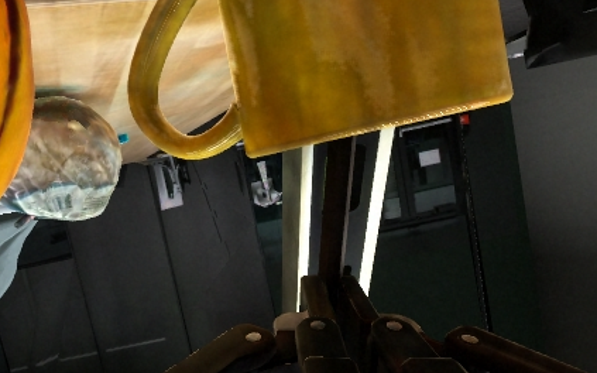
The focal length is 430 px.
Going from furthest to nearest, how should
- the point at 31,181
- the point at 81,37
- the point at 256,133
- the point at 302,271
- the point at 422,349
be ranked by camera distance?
the point at 31,181, the point at 81,37, the point at 302,271, the point at 256,133, the point at 422,349

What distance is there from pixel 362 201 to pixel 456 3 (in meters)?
0.092

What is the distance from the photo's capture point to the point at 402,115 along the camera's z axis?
0.375 feet

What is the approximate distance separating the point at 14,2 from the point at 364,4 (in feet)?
0.263

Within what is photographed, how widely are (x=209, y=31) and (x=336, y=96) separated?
0.242 metres

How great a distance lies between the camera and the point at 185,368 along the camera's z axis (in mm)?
94

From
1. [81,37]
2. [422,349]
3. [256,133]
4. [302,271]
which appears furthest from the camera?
[81,37]

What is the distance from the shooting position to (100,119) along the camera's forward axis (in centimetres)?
39.0

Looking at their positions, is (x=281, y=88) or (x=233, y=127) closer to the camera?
(x=281, y=88)

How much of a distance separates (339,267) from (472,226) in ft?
3.703

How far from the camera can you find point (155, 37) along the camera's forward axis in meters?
0.153

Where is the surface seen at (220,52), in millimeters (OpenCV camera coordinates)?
(-72, -120, 393)

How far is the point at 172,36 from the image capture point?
161 millimetres

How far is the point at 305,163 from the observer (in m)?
0.166

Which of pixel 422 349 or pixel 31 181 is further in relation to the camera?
pixel 31 181

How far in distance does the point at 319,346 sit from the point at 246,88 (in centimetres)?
7.9

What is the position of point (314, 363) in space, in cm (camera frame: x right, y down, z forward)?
(0.3, 3.9, 9.2)

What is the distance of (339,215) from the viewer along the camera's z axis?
150mm

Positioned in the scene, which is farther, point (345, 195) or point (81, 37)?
point (81, 37)

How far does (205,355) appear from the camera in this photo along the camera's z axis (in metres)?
0.100

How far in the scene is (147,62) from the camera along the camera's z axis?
6.07 inches

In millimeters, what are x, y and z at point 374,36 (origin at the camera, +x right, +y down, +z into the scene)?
(18, -37, 113)
